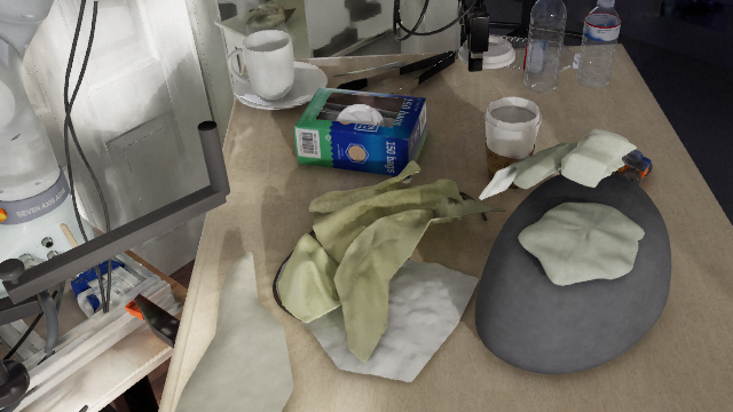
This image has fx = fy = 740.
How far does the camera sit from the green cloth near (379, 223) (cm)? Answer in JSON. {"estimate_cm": 101.0}
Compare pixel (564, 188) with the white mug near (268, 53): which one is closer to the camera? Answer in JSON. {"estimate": "pixel (564, 188)"}
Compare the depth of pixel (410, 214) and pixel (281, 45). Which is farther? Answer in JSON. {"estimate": "pixel (281, 45)"}
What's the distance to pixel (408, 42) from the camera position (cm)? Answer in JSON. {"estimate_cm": 193.3}
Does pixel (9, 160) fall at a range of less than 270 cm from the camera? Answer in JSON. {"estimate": true}
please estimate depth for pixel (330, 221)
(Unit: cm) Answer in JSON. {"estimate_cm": 104.1}
